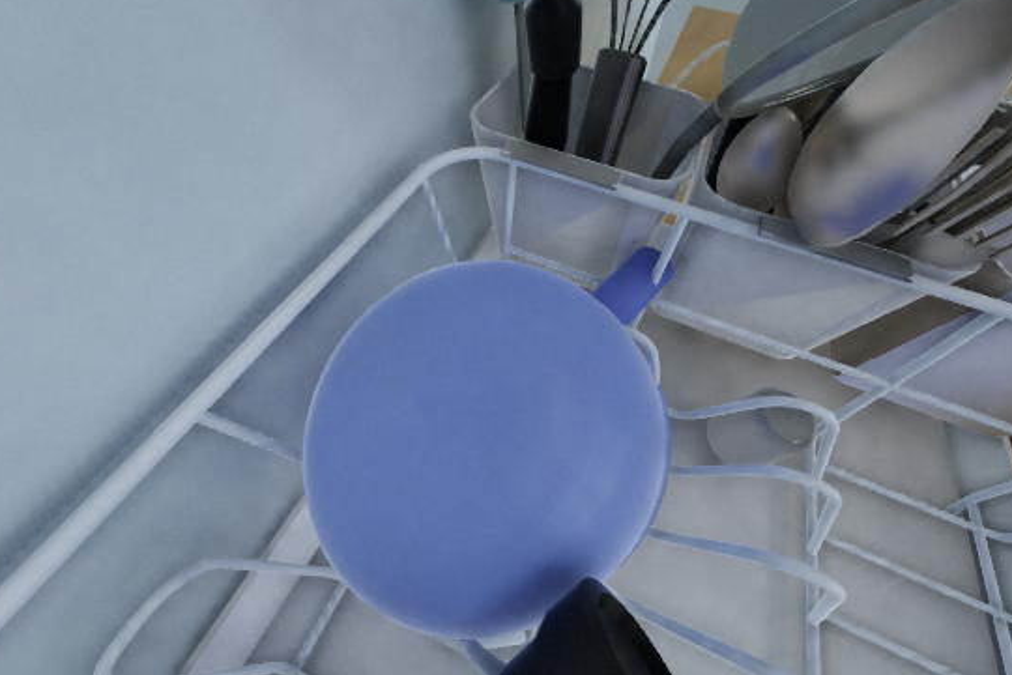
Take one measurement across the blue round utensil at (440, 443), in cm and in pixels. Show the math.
Physical size ≈ 10.2 cm
Opposite edges: (303, 443), (671, 443)
Apparent size = 671 − 303 = 368 px
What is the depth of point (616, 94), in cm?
16.8
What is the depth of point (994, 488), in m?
0.164
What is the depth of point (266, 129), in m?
0.094
